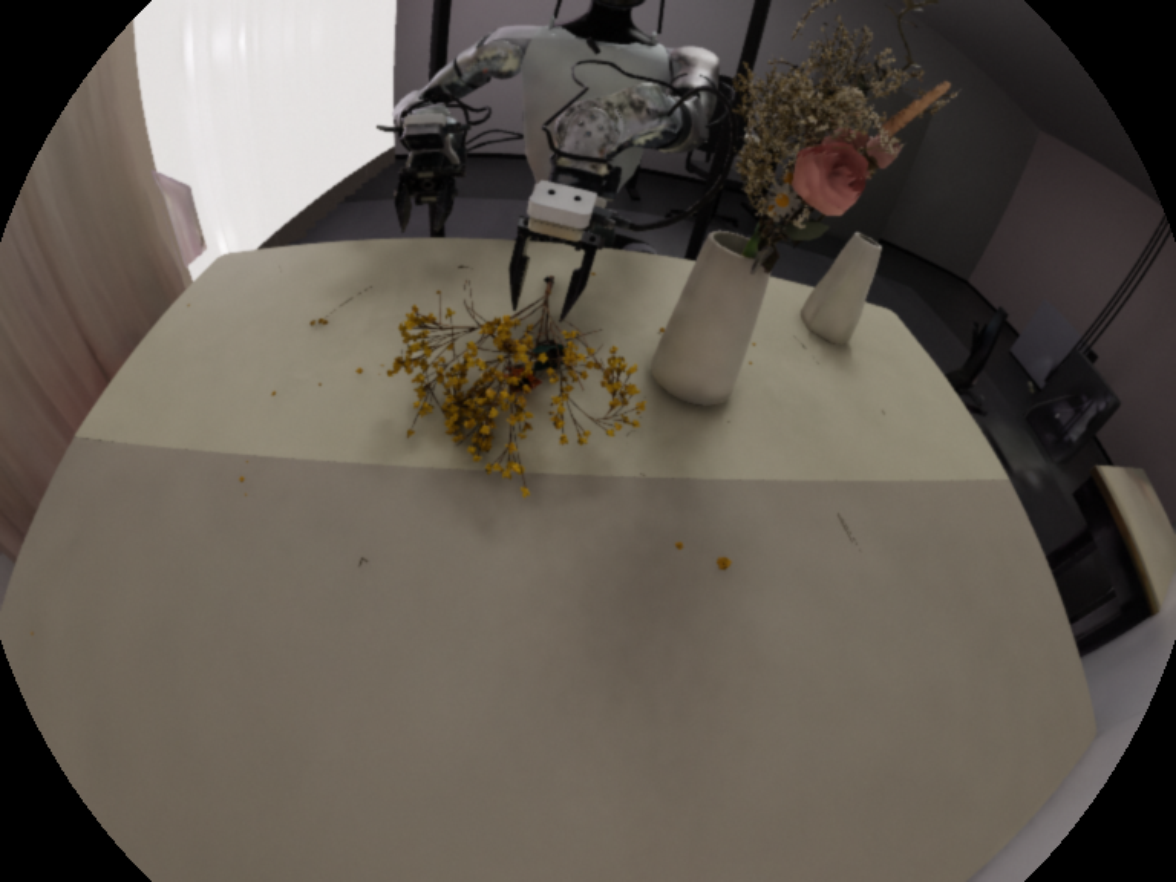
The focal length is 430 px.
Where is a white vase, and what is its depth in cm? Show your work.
Pixel: (712, 346)
Opposite edges: (675, 304), (753, 333)
Apparent span = √((753 - 675)² + (333 - 304)²) = 83 px
True span ≈ 6.8 cm
Depth = focal length × true span / apparent span = 430 × 6.8 / 83 = 35.2 cm
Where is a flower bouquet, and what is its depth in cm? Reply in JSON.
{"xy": [527, 382], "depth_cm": 33.3}
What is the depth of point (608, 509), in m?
0.289
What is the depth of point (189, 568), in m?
0.198
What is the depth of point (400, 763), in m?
0.165
